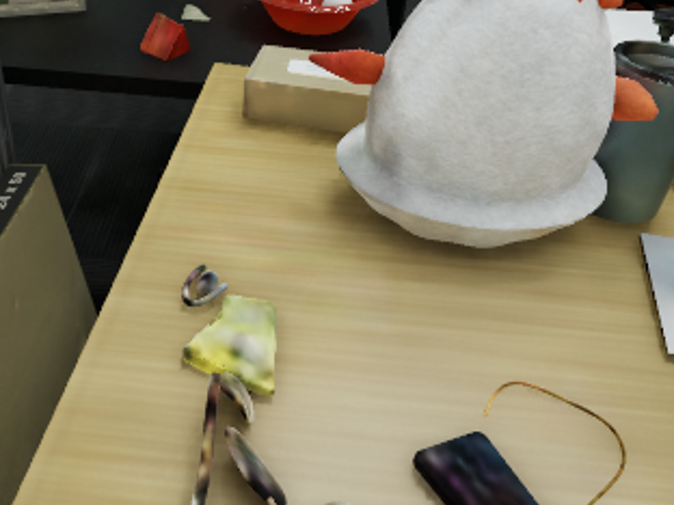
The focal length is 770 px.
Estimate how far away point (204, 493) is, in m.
0.405
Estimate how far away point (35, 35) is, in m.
0.940
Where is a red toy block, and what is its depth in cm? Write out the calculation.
Position in the image: (167, 31)
Endpoints: (146, 29), (185, 51)
Size in the image = sqrt((185 - 146)^2 + (51 - 29)^2) = 45 px
Actual size ≈ 5.1 cm
Distance = focal length * actual size / size in the image = 770 * 5.1 / 45 = 87.3 cm
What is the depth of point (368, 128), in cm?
59.4
